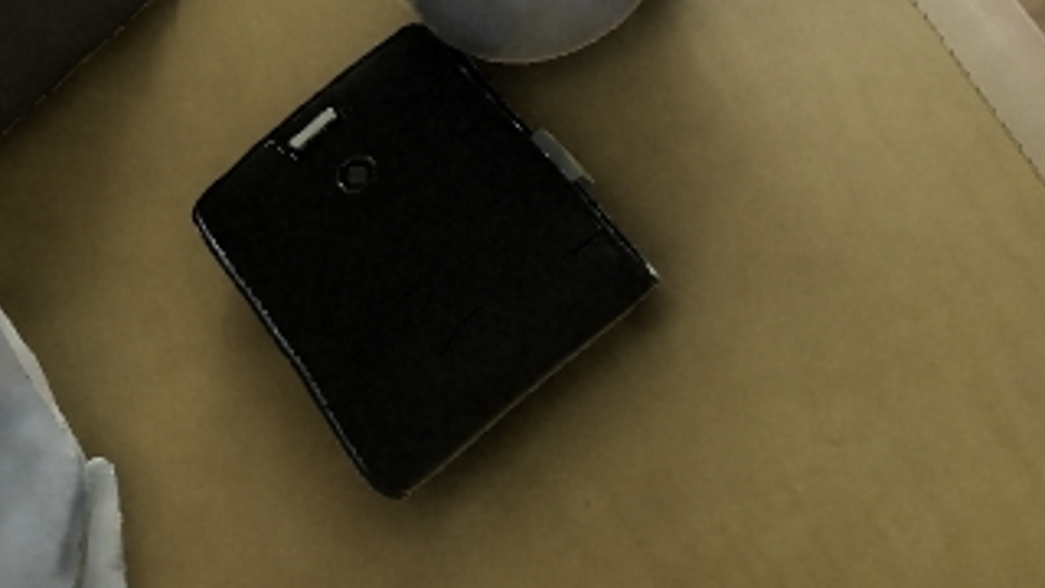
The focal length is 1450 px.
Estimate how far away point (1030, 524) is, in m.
0.31
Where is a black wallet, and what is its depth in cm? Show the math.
Location: (442, 256)
Endpoints: (285, 358), (551, 135)
Span in the image = sqrt((551 - 285)**2 + (358 - 135)**2) = 347 px
True span ~ 8.7 cm
Depth = focal length * true span / span in the image = 1450 * 8.7 / 347 = 36.4 cm
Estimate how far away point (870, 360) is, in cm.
33.9
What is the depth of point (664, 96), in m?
0.39
